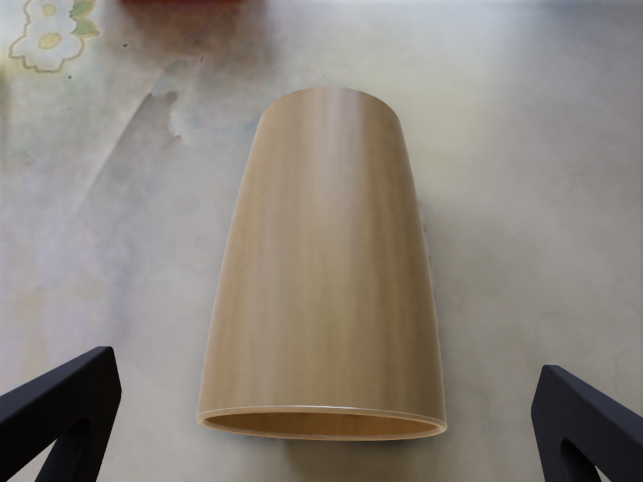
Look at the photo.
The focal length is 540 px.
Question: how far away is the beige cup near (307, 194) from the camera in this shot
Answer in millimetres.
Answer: about 149 mm

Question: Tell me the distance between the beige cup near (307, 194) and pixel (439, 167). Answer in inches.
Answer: about 4 in

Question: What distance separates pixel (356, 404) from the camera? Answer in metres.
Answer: about 0.12 m

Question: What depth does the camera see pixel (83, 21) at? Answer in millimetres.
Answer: about 247 mm

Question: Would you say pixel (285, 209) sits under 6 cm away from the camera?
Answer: no

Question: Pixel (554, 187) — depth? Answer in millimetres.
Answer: about 217 mm

